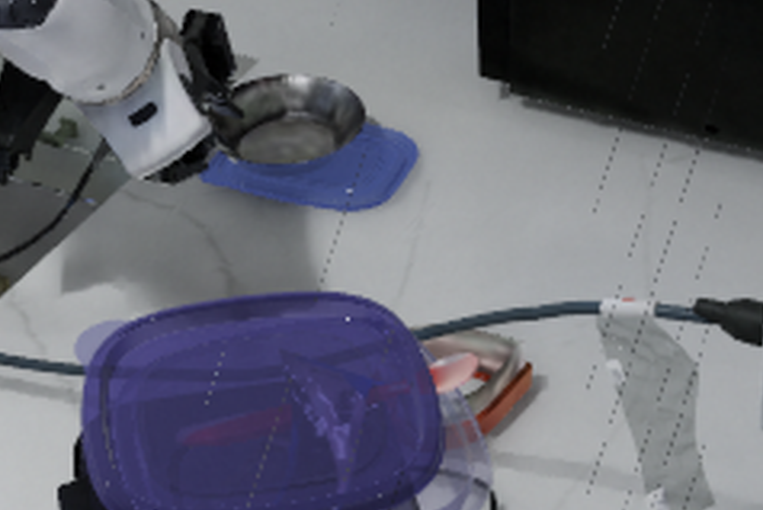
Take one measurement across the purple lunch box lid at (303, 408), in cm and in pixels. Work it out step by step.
Actual size ≈ 17.1 cm
Opposite edges: (83, 445), (435, 386)
Size in pixels = √((435 − 83)² + (445 − 386)²) = 357 px
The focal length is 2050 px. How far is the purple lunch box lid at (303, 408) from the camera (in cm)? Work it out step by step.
Distance = focal length × actual size ÷ size in pixels = 2050 × 17.1 ÷ 357 = 98.2 cm
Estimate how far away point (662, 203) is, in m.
1.626
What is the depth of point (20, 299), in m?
1.570
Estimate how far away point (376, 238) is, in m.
1.609
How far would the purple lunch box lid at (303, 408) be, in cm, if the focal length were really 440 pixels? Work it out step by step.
Distance = focal length × actual size ÷ size in pixels = 440 × 17.1 ÷ 357 = 21.1 cm
